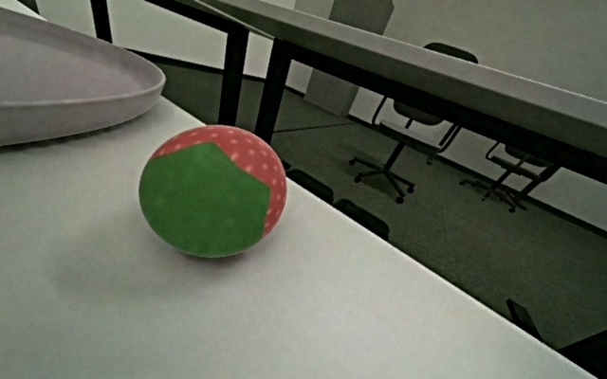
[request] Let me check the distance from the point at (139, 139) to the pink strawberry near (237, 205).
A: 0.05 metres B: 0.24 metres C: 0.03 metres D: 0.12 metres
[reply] D: 0.12 metres
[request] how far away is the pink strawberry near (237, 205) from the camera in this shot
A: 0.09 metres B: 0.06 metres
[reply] B: 0.06 metres
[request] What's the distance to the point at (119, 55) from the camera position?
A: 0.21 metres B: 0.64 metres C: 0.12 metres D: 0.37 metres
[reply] A: 0.21 metres
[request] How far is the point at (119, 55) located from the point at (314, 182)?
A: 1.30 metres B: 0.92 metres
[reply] B: 0.92 metres
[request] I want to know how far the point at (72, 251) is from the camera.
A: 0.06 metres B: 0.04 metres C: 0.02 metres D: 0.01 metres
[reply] A: 0.06 metres
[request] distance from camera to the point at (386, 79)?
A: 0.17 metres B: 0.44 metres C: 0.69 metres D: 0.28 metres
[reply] C: 0.69 metres
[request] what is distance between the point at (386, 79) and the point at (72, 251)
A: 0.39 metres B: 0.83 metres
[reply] B: 0.83 metres
